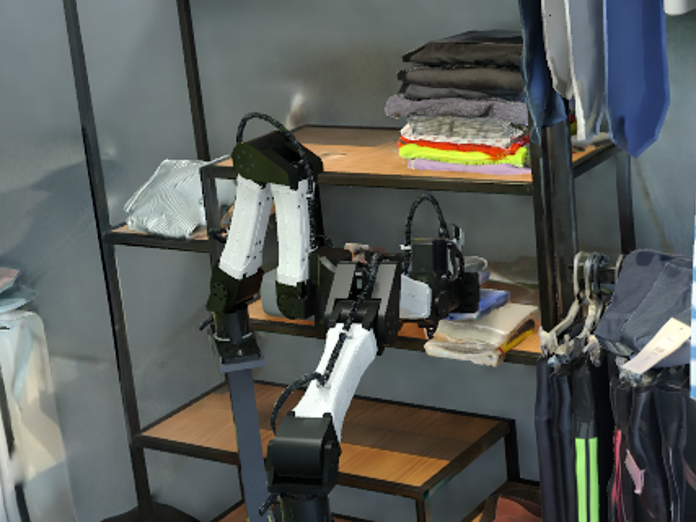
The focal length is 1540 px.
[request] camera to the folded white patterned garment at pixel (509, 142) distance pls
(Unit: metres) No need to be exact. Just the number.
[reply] 2.6
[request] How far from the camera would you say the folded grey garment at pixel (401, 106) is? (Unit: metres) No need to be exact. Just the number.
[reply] 2.7
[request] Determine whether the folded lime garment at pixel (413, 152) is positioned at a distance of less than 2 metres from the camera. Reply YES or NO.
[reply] NO
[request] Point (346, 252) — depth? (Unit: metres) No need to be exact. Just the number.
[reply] 2.5
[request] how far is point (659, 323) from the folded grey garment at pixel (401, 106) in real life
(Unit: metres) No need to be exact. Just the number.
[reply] 0.7
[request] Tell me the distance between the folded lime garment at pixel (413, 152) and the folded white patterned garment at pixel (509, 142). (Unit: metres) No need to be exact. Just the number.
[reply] 0.2
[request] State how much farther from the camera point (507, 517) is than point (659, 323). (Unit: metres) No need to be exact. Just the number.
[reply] 0.5
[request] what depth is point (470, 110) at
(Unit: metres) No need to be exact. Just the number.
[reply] 2.6
